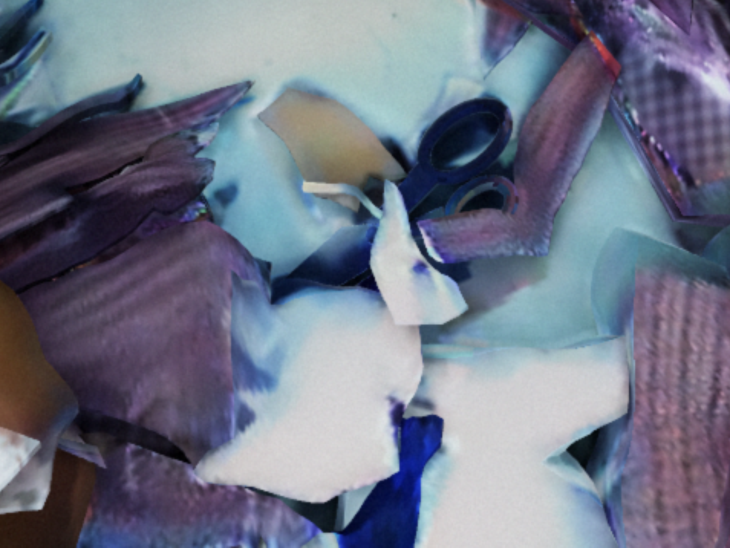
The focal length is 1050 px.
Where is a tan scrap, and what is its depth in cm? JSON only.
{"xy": [328, 155], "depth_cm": 67.8}
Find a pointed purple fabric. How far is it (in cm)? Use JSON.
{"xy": [95, 144], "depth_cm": 63.7}
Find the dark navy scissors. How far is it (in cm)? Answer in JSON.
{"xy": [418, 190], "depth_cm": 67.6}
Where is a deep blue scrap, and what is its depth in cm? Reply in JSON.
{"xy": [423, 440], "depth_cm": 59.9}
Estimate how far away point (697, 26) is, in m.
0.67
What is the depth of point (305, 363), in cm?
62.1
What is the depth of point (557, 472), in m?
0.61
